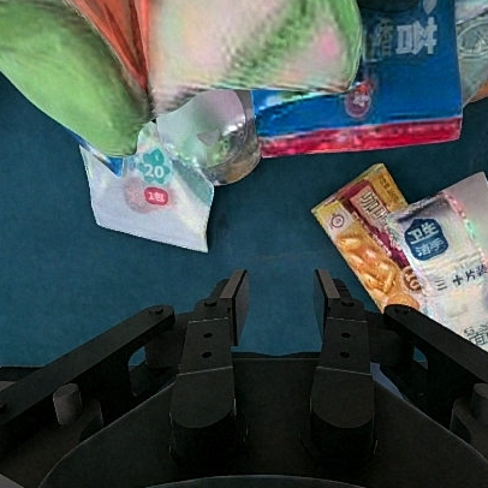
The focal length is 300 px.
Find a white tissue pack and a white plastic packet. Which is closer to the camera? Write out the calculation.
White tissue pack: at (447, 222), depth ≈ 24.0 cm
White plastic packet: at (125, 206), depth ≈ 26.8 cm
Comparison: 24.0 < 26.8
Closer: white tissue pack
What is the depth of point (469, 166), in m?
0.287
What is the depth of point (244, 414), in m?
0.064
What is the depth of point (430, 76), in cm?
17.8
